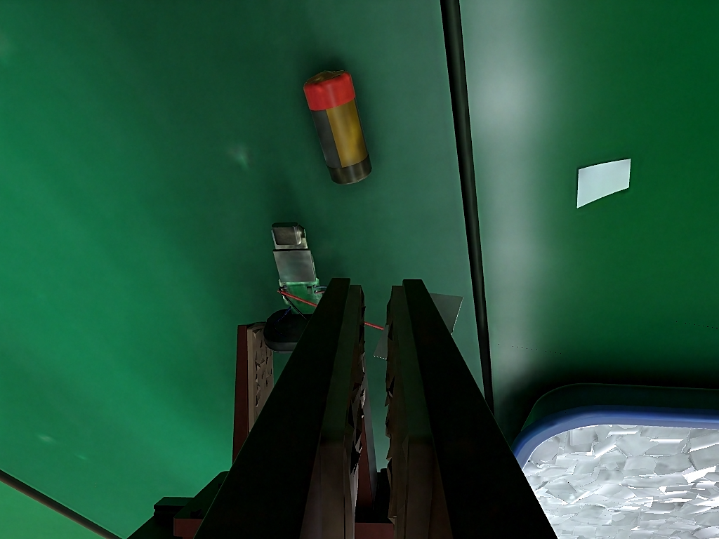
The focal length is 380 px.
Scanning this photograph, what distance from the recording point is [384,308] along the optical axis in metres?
0.197

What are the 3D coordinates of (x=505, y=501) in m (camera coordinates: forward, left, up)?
(0.026, -0.010, -0.016)

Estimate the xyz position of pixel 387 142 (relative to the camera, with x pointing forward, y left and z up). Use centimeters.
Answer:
(14.4, -1.1, 4.8)

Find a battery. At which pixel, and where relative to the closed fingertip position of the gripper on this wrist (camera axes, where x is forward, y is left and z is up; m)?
[325,101], offset (0.048, 0.014, 0.066)

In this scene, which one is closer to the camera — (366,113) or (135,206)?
(366,113)

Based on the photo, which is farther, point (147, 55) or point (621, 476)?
point (621, 476)

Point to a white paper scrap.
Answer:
(601, 180)

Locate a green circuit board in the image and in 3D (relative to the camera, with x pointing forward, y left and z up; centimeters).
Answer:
(285,238), at (13.1, 2.5, 1.1)

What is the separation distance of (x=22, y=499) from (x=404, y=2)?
1.609 feet

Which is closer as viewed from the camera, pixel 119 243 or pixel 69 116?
pixel 69 116

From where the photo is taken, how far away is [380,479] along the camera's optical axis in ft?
0.516

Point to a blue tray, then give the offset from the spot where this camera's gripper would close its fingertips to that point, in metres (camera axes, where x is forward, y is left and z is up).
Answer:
(607, 410), offset (0.111, -0.116, -0.055)

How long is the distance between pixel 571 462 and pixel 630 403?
0.250 ft

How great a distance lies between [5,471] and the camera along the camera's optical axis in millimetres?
326

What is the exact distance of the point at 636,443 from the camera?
0.777 feet

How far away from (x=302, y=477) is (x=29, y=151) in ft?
0.609

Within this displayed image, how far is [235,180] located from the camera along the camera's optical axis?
0.155 meters

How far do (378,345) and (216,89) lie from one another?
0.108 meters

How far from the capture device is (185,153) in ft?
0.488

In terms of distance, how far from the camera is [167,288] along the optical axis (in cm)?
19.2

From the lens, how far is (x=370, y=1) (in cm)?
11.7
